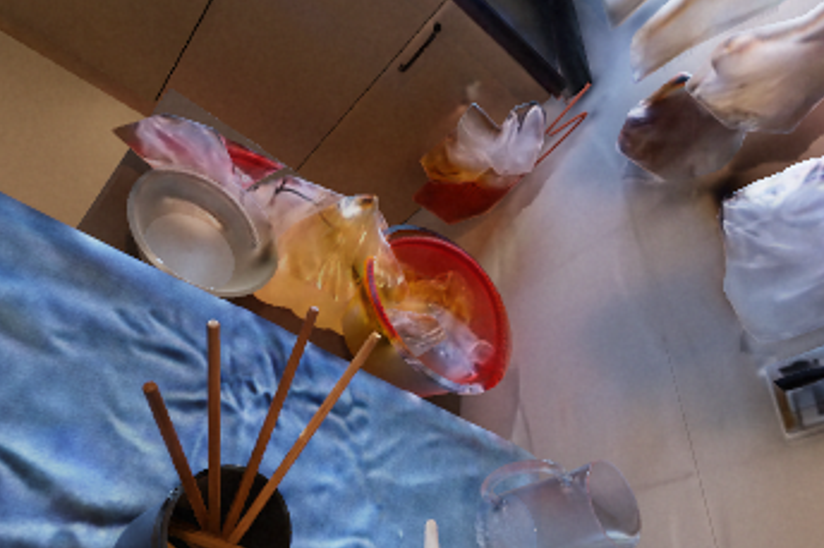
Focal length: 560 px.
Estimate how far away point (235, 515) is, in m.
0.362
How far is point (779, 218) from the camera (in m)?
0.590
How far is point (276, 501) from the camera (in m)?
0.363
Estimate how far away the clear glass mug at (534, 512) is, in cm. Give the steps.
Real span ≈ 16.9 cm
Edge pixels: (474, 523), (634, 495)
Apparent span = √((634 - 474)² + (523 - 495)²) = 162 px
Depth = focal length · real span / apparent span = 560 · 16.9 / 162 = 58.4 cm
